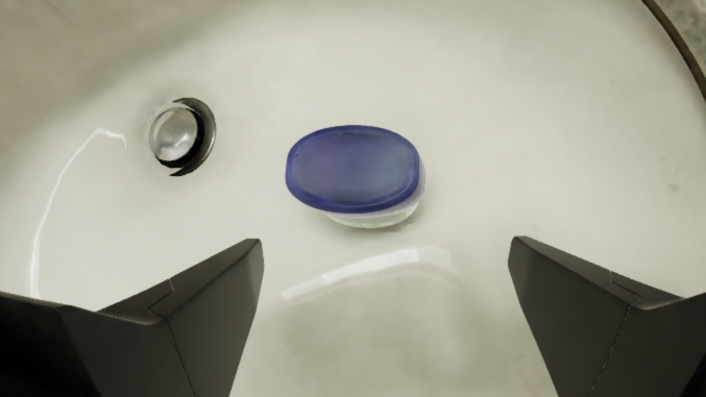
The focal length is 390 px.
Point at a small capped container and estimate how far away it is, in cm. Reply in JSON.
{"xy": [339, 187], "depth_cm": 14.6}
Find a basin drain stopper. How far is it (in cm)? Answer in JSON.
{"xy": [164, 143], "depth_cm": 21.4}
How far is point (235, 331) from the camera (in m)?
0.085
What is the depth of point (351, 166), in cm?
14.6
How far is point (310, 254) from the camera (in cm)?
20.0
